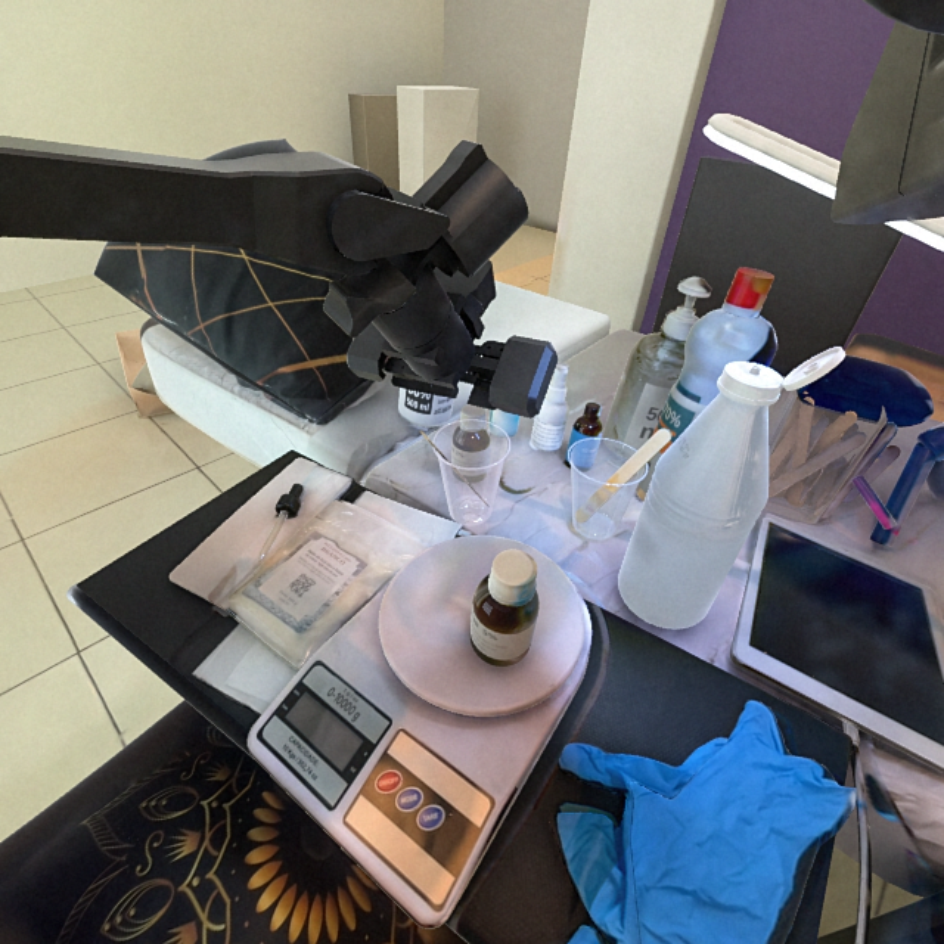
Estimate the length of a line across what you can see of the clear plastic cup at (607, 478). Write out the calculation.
Actual size ≈ 9.9 cm
Opposite edges: (607, 438), (607, 538)
Size in pixels = 538 − 438 = 100 px
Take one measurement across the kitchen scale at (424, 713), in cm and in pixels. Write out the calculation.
Actual size ≈ 22.0 cm
Opposite edges: (330, 836), (578, 589)
Size in pixels = √((578 − 330)² + (836 − 589)²) = 350 px
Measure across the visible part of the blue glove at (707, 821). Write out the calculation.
Actual size ≈ 12.5 cm
Opposite edges: (631, 821), (846, 821)
Size in pixels = 846 − 631 = 215 px
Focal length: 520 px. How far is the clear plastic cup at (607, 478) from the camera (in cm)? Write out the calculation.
Distance = focal length × actual size / size in pixels = 520 × 9.9 / 100 = 51.5 cm
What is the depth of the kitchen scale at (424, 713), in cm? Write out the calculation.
Distance = focal length × actual size / size in pixels = 520 × 22.0 / 350 = 32.7 cm
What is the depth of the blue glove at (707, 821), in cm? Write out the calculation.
Distance = focal length × actual size / size in pixels = 520 × 12.5 / 215 = 30.2 cm
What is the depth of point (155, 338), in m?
0.858
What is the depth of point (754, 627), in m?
0.435
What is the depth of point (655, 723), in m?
0.357
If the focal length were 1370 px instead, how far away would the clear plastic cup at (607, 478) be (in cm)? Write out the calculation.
Distance = focal length × actual size / size in pixels = 1370 × 9.9 / 100 = 135.6 cm
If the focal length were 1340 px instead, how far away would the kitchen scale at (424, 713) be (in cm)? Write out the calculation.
Distance = focal length × actual size / size in pixels = 1340 × 22.0 / 350 = 84.2 cm
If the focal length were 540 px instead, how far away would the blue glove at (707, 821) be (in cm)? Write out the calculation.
Distance = focal length × actual size / size in pixels = 540 × 12.5 / 215 = 31.4 cm
